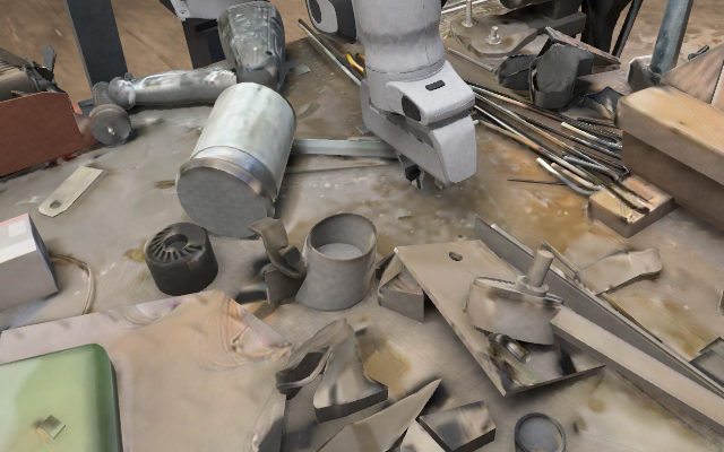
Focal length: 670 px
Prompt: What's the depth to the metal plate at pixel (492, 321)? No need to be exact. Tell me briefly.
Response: Roughly 0.59 meters from the viewpoint.

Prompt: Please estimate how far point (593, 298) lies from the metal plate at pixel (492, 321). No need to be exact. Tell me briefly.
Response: Estimated: 0.14 meters.

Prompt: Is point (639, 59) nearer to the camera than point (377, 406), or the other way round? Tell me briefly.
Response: Pretty sure it's point (377, 406).

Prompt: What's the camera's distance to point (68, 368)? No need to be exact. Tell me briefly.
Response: Somewhere near 0.59 meters.

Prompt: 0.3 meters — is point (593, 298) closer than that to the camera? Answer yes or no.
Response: No

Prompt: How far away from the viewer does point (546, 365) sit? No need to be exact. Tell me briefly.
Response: Roughly 0.59 meters.

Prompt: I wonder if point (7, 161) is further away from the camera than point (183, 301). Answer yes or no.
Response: Yes

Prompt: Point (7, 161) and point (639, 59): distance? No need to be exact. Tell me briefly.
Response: I get 0.88 meters.

